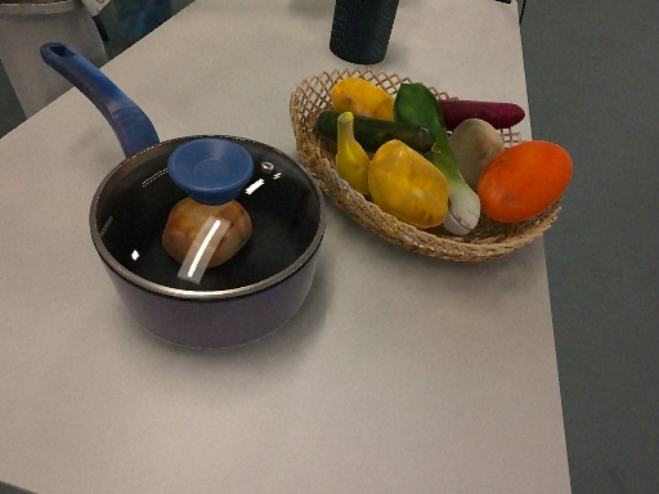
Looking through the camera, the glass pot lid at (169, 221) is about 0.285 m away.
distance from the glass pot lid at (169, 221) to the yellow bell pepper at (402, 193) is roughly 0.199 m
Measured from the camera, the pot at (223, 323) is 0.294 m away.
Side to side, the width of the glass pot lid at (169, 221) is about 0.168 m.
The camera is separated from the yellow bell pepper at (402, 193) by 0.376 m.
